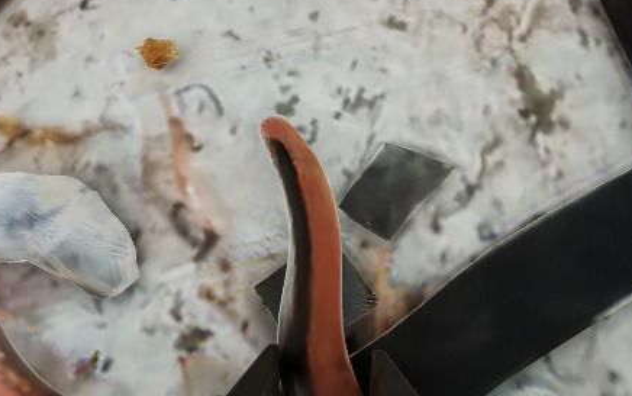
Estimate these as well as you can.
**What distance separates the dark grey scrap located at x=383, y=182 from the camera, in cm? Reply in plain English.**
Along the camera's viewing axis, the dark grey scrap located at x=383, y=182 is 15.3 cm out.

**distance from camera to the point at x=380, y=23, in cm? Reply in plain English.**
In camera coordinates, the point at x=380, y=23 has a depth of 18.0 cm.

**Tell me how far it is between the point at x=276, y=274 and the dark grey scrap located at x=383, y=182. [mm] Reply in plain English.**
In the real scene, the point at x=276, y=274 and the dark grey scrap located at x=383, y=182 are separated by 56 mm, point to point.

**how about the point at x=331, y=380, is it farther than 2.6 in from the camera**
Yes.

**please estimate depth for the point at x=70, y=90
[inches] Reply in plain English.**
In camera coordinates, the point at x=70, y=90 has a depth of 6.6 in.

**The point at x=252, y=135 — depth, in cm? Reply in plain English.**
The point at x=252, y=135 lies at roughly 16.3 cm from the camera.

